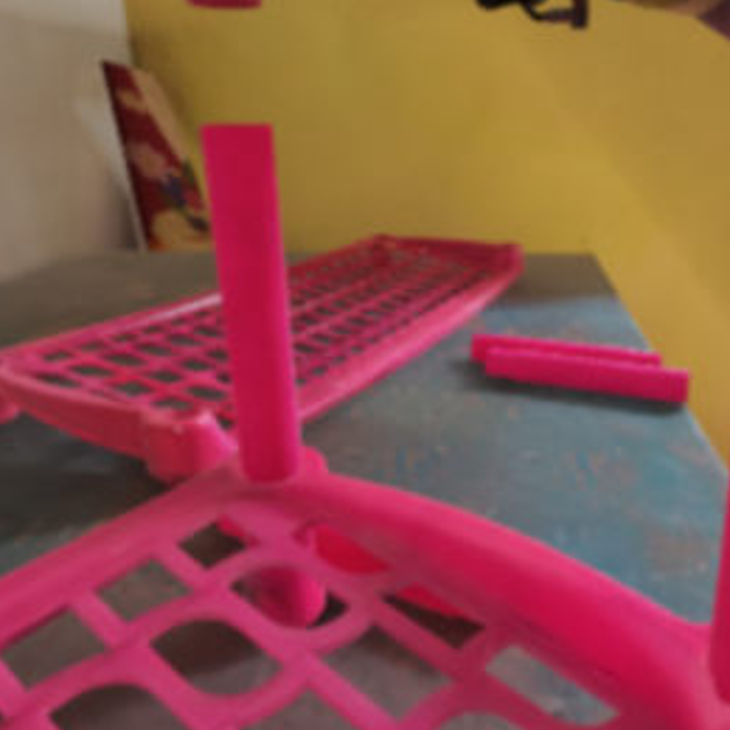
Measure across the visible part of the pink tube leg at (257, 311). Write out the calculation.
True size ~ 14.5 cm
Edges: (235, 123), (277, 482)
Size in the image = sqrt((277 - 235)**2 + (482 - 123)**2) = 361 px
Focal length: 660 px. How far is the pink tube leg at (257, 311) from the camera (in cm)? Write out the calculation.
Distance = focal length * true size / size in the image = 660 * 14.5 / 361 = 26.5 cm
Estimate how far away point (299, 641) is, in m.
0.212
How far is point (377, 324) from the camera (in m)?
0.678
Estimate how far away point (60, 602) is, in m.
0.218
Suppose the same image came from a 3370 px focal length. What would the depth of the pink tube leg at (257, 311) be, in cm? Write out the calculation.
Distance = focal length * true size / size in the image = 3370 * 14.5 / 361 = 135.4 cm
